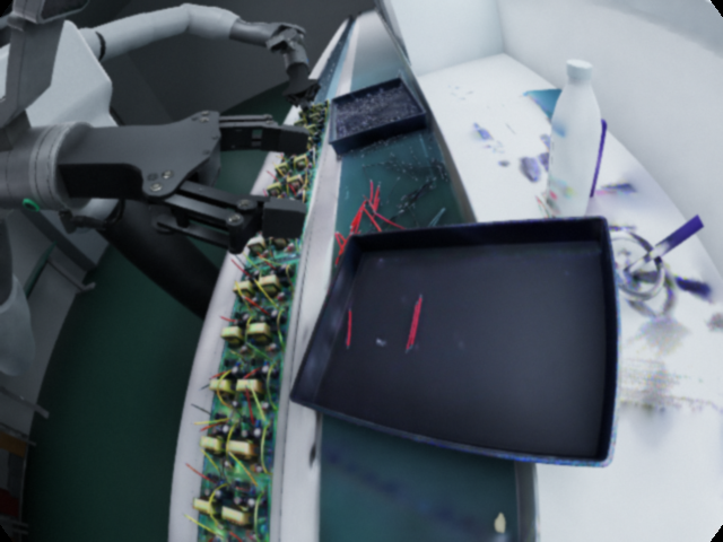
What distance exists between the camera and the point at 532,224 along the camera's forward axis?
20.7 cm

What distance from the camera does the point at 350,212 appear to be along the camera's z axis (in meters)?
0.387

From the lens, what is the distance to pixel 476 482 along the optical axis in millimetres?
171

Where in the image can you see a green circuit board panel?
(238,409)

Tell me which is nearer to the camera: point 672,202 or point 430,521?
point 430,521

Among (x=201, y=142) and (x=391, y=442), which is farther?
(x=391, y=442)

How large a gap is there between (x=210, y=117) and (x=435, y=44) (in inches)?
36.73

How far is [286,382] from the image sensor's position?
0.925 ft

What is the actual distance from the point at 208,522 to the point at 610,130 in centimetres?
88.7

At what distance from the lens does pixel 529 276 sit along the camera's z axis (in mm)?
211

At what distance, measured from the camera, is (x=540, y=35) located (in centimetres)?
52.9

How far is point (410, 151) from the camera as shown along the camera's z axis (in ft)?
1.409

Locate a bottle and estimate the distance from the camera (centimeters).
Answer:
[573, 164], 28.4 centimeters

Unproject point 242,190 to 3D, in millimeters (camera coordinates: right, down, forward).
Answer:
(-986, -668, 2328)

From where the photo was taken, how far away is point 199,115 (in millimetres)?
154

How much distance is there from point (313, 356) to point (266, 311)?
0.125 m

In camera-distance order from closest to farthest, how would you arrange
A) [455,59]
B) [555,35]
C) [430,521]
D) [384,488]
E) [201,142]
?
[201,142]
[430,521]
[384,488]
[555,35]
[455,59]

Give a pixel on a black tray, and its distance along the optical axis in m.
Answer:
(549,349), 0.175 m

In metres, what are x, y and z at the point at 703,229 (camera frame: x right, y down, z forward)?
(0.499, -0.060, 0.236)

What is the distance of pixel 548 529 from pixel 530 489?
0.125 m
